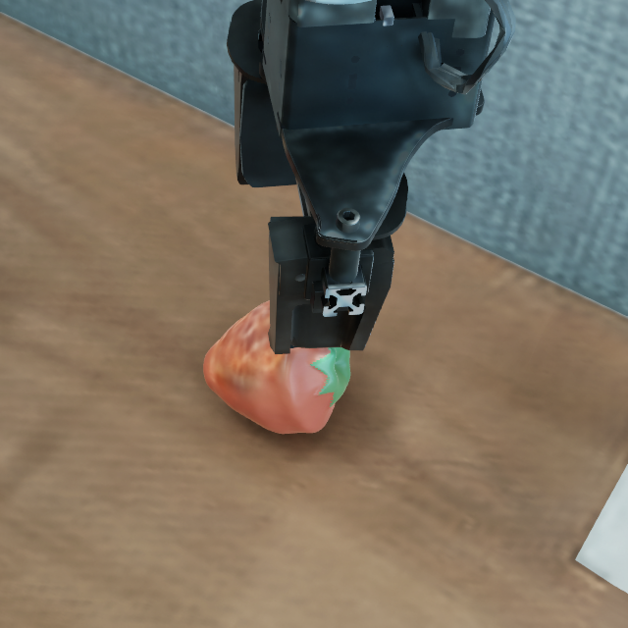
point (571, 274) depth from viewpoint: 56 cm
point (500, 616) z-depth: 46 cm
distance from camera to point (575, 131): 53 cm
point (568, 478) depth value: 50 cm
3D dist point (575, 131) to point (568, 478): 11 cm
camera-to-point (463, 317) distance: 54 cm
